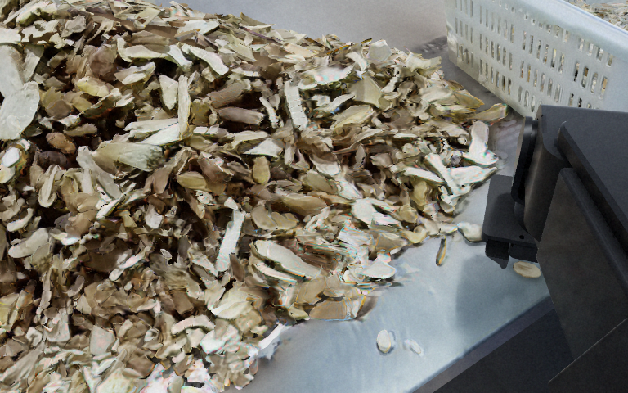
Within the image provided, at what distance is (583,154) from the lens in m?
0.240

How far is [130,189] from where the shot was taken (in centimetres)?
44.4

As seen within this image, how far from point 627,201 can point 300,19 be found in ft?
2.696

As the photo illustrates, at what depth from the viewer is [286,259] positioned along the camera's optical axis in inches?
18.84

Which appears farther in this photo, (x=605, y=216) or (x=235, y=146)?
(x=235, y=146)

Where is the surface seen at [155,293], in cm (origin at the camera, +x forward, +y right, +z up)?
(45.9, -15.4, -9.5)

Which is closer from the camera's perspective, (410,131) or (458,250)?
(458,250)

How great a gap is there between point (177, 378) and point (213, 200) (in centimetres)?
17.3

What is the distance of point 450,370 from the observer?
1.432 feet

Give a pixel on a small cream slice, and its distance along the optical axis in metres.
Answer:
(531,271), 0.478 metres

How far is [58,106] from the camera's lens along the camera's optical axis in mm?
440

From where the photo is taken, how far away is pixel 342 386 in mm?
427

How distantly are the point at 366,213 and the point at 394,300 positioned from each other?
0.100 meters

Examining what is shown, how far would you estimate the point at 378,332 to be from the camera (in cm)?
45.8

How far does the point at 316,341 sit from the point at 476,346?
150mm

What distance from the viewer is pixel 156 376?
0.454 m

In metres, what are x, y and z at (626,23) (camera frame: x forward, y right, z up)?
(0.651, 0.433, 0.239)
